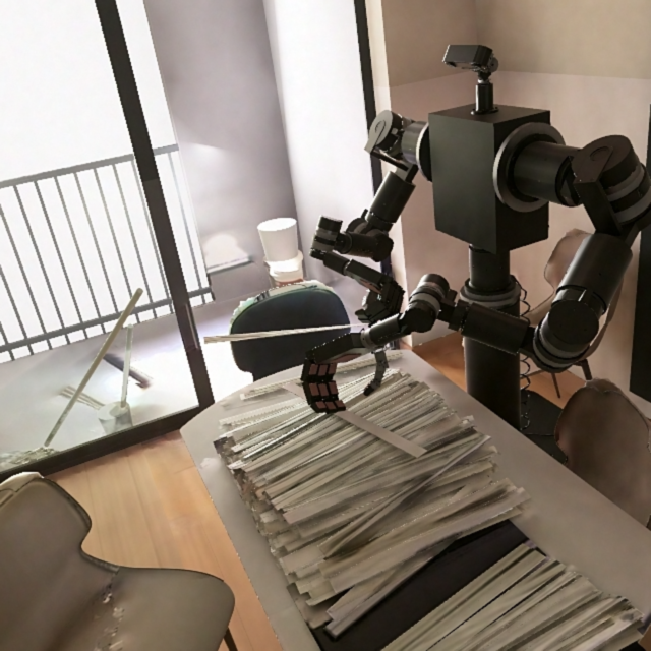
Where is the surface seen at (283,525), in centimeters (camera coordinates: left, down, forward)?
(9.1, 43.3, 144.2)

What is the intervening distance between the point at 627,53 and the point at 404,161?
0.899 metres

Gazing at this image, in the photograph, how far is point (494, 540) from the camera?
4.728 ft

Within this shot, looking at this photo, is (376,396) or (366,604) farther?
(376,396)

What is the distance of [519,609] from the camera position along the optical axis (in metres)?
1.261

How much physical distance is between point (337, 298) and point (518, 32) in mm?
1376

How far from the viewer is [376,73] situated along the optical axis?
120.38 inches

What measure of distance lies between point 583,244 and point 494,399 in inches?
29.50

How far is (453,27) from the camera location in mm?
3021

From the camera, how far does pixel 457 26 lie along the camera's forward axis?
302.7cm

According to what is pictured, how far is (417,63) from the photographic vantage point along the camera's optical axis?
301.1cm

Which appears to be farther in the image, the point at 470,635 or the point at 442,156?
the point at 442,156

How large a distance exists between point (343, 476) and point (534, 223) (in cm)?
84.3

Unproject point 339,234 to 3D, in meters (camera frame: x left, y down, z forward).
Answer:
(-0.044, -0.293, 2.143)

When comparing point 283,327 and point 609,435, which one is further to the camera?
point 283,327

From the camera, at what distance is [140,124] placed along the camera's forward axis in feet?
9.130

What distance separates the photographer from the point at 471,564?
1.393 metres

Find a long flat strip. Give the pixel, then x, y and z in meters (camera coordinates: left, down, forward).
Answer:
[406, 447], at (-0.186, 0.280, 1.532)

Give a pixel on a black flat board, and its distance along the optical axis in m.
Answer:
(495, 538), 1.446 m
